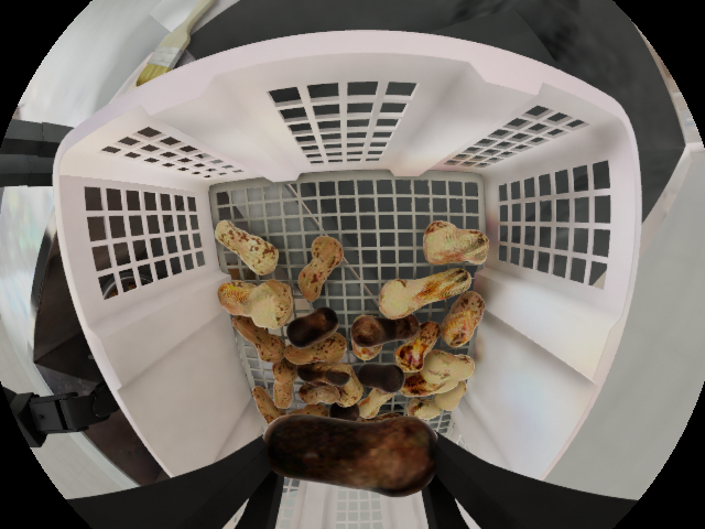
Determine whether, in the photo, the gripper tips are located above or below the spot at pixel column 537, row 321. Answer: below
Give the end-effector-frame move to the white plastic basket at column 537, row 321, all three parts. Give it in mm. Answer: 143 right; 10 up; 87 forward
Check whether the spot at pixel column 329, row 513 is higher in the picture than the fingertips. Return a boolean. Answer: false
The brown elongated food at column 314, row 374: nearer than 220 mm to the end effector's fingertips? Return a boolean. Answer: true
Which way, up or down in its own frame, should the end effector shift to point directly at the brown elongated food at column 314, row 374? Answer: down
